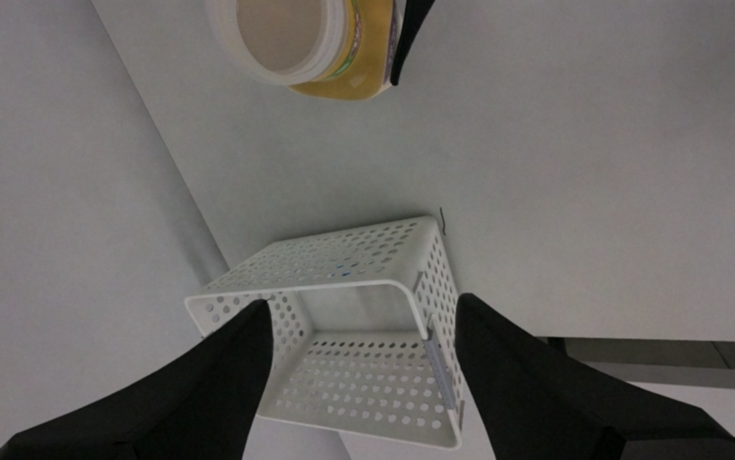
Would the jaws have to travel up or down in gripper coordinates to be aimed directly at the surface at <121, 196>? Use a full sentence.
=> In the gripper's frame, pointing straight at the surface at <121, 196> requires the gripper to move down.
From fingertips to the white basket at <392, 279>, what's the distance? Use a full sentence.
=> The distance from the fingertips to the white basket at <392, 279> is 11.3 cm.
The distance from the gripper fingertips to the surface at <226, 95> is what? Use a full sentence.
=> The surface at <226, 95> sits 35.9 cm from the gripper's fingertips.
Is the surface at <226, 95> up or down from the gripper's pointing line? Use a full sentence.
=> For pointing at the surface at <226, 95>, the required vertical shift in the gripper frame is up.
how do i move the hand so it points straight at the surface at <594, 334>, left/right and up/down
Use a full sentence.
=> Aiming the tool tip at the surface at <594, 334> without moving forward requires 23.9 cm to the right and 15.1 cm down.
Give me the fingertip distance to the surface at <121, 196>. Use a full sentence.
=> The separation between the fingertips and the surface at <121, 196> measures 41.2 cm.
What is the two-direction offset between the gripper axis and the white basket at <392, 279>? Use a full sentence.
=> In the tool frame, pointing the fingers straight at the white basket at <392, 279> calls for a shift of 2.1 cm to the right and 4.3 cm down.
